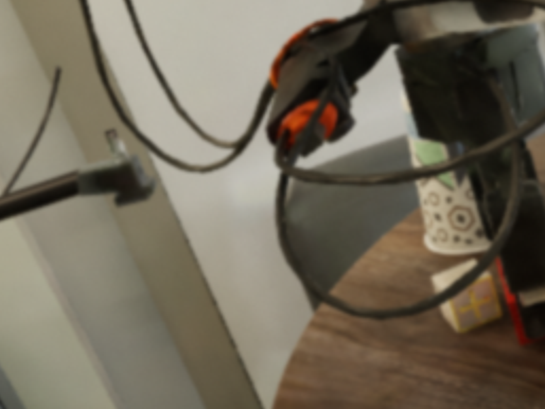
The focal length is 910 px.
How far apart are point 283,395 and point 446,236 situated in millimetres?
176

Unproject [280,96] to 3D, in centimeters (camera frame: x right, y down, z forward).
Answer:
(0.5, -5.2, 45.8)

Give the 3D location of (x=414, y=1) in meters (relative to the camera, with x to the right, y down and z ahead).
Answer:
(0.065, -0.091, 0.422)

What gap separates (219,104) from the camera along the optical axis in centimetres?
213.2

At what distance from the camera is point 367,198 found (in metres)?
1.814

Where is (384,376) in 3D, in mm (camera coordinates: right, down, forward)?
(67, 103, 536)

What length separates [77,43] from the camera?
209.7cm

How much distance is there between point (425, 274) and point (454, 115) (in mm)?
202

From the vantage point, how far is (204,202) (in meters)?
2.221

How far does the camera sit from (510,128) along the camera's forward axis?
37.7cm

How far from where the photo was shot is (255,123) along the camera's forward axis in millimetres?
563

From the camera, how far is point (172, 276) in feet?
7.503

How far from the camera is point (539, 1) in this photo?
0.368 m

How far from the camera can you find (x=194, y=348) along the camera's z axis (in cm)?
235.8
